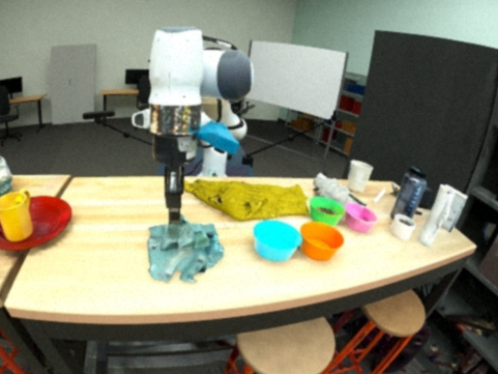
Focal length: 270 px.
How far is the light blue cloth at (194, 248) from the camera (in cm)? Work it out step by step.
Physical size ≈ 17.4 cm
Edge pixels: (148, 248), (223, 248)
Apparent size = 223 - 148 = 75 px
Distance from the camera = focal length × physical size / apparent size = 270 × 17.4 / 75 = 62.6 cm
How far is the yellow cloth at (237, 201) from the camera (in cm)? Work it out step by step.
Physical size ≈ 33.7 cm
Edge pixels: (198, 199), (306, 205)
Apparent size = √((306 - 198)² + (205 - 199)²) = 108 px
Distance from the camera = focal length × physical size / apparent size = 270 × 33.7 / 108 = 84.2 cm
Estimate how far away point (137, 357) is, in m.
1.191
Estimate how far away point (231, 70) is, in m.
0.419
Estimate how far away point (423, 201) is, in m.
0.974
